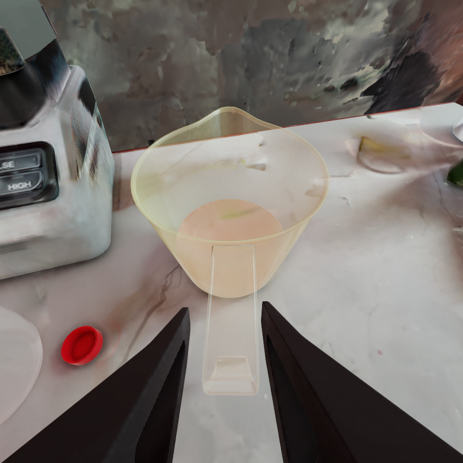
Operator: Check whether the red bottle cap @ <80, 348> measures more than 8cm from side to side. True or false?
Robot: false
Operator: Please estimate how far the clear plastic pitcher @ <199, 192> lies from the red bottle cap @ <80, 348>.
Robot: approx. 19.1cm
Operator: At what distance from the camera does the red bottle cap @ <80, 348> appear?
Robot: approx. 20.3cm
